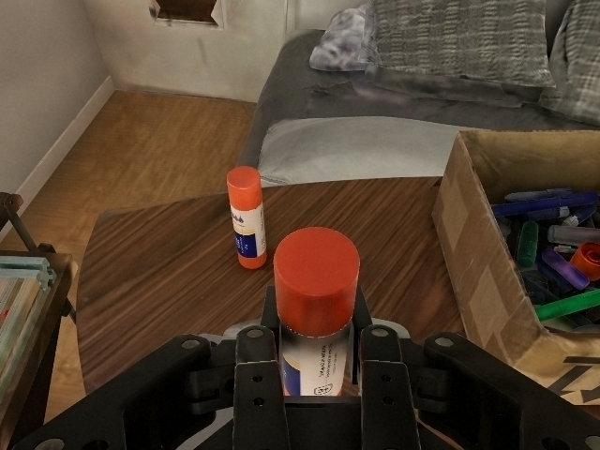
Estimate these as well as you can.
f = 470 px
camera to the blue pen at pixel (581, 199) distance pls
I need it in centimetres.
44 cm

What depth does the camera see the point at (532, 162) at (centimetres)?
43 cm

From where this photo was taken, how far away is the point at (522, 168) (centimetres)?
44 cm

Find the depth of the glue stick at pixel (247, 251). I need it in centimetres.
42 cm

How much more depth does the point at (89, 266) have than the green highlighter at pixel (573, 307) (centimetres)?
8 cm

Report the depth difference of the point at (291, 77) with respect to the point at (524, 78). I need it in centimetres.
32 cm

Estimate the true distance between the green highlighter at pixel (573, 307) and the blue pen at pixel (581, 199). I need it in centimetres.
13 cm

i need the depth for the dark green felt pen at pixel (528, 260)
I need it in centimetres.
39 cm

